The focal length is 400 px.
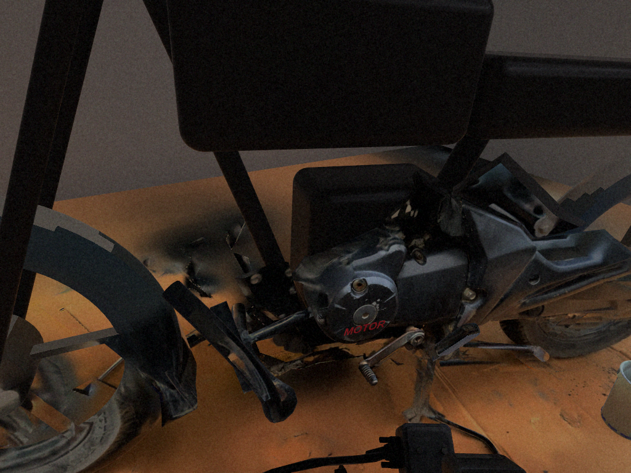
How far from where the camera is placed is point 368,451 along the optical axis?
32.1 cm

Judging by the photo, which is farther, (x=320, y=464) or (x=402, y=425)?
(x=402, y=425)

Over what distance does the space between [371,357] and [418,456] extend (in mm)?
370

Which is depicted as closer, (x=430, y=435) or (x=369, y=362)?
(x=430, y=435)

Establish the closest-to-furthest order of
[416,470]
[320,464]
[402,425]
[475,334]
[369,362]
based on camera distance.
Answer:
1. [320,464]
2. [416,470]
3. [402,425]
4. [475,334]
5. [369,362]

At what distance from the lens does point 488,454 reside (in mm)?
244

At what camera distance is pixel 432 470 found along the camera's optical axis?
12.29 inches

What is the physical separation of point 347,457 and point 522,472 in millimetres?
116

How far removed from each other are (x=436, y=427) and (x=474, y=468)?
0.109m

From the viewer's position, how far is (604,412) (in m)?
0.970

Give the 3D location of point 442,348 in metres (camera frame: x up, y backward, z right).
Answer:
(-0.193, -0.693, 0.218)

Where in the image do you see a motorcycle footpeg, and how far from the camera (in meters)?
[448, 343], 0.674 meters

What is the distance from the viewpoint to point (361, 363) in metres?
0.675

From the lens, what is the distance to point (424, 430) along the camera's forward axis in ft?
1.075

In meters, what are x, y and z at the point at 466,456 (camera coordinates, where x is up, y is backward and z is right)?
(-0.131, -0.240, 0.090)

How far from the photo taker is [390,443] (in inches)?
12.94

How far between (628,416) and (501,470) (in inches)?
37.56

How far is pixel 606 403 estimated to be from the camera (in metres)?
0.969

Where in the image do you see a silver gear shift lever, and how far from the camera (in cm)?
(410,334), 71.9 cm
